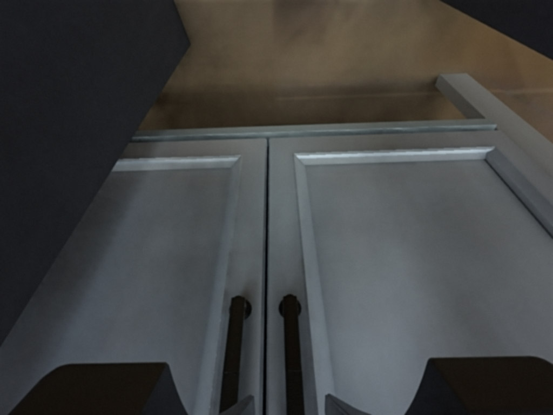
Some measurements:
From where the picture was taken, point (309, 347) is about 0.197 m away.
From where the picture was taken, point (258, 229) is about 0.273 m away.
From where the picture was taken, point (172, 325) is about 0.220 m away.
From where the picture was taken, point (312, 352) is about 0.194 m away.
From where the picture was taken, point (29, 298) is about 0.163 m away.
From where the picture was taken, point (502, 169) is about 0.327 m away.
